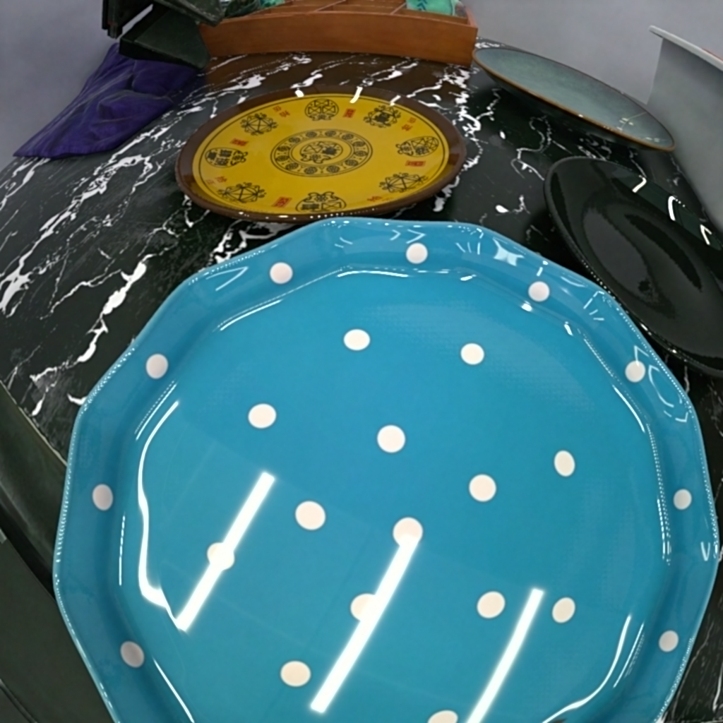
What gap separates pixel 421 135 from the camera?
182 mm

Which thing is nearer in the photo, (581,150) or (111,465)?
(111,465)

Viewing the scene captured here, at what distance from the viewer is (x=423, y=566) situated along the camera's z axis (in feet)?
0.272

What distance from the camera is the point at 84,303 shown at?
0.132 m

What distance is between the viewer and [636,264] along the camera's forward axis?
0.474 ft

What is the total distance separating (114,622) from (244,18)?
494 mm

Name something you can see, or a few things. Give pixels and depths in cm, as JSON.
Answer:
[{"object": "yellow patterned plate", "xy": [299, 174], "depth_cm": 16.5}, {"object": "grey blue plate", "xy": [509, 70], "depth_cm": 27.0}, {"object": "purple cloth", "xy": [115, 86], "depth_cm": 23.2}]

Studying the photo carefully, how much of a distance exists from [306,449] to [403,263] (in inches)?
2.74

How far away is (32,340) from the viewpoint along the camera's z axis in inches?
4.83

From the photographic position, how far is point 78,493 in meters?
0.073

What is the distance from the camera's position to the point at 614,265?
145 mm

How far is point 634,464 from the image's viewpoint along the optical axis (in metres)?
0.094

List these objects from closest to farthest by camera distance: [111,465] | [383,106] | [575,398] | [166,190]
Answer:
[111,465] → [575,398] → [166,190] → [383,106]

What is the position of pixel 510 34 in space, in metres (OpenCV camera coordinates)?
(0.237, -0.520, 0.384)

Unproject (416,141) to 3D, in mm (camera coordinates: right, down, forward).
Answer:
(32, -125, 181)

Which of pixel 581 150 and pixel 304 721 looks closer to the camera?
pixel 304 721

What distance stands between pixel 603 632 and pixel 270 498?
10.7cm

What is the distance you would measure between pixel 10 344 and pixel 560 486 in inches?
9.30
